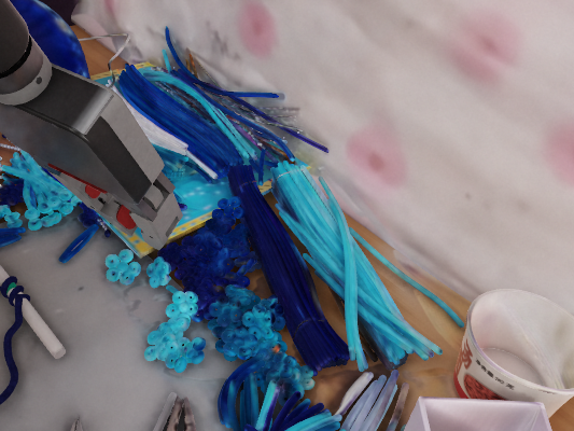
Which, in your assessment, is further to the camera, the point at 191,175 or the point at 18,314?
the point at 191,175

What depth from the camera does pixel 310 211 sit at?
735 mm

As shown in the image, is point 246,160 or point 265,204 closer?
point 265,204

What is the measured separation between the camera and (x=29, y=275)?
0.66 m

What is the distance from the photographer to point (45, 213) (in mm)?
738

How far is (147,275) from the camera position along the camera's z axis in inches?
26.94

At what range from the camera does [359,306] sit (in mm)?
637

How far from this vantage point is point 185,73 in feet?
3.12

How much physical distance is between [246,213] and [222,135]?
6.28 inches

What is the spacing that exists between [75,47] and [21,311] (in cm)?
39.9

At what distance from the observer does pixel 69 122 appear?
1.369 ft

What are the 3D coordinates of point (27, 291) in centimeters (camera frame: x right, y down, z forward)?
(-26.7, 7.8, 64.1)

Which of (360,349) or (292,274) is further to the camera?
(292,274)

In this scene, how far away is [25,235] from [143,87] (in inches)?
12.44

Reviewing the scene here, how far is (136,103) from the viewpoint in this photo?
0.91 metres

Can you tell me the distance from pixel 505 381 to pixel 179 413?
0.28 m

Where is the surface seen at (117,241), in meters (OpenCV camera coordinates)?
(-0.194, 0.030, 0.719)

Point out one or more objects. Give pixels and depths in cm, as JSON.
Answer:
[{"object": "pipe cleaner flower", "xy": [289, 390], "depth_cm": 58.1}, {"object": "patterned cup", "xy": [555, 345], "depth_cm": 62.8}, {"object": "dark blue pipe cleaner", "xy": [14, 373], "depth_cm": 55.1}]
